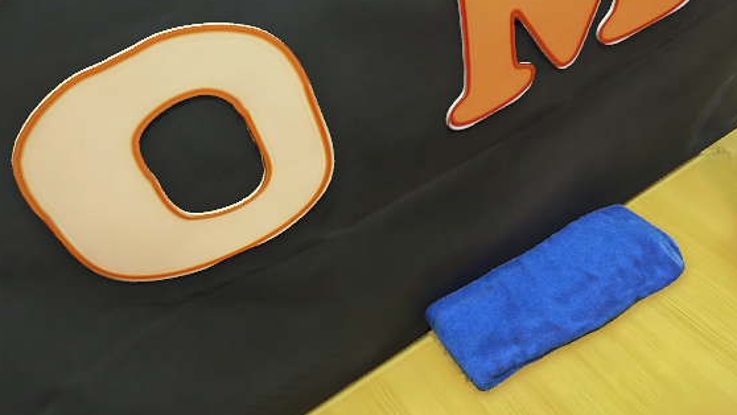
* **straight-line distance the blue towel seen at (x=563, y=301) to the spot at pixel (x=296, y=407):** 42.8 centimetres
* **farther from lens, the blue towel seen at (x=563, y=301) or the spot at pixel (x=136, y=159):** the blue towel seen at (x=563, y=301)
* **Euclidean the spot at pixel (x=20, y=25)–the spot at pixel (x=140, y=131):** 14.5 centimetres
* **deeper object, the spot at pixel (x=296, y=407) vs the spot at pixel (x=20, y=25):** the spot at pixel (x=296, y=407)
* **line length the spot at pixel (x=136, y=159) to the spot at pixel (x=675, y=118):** 88.2 centimetres
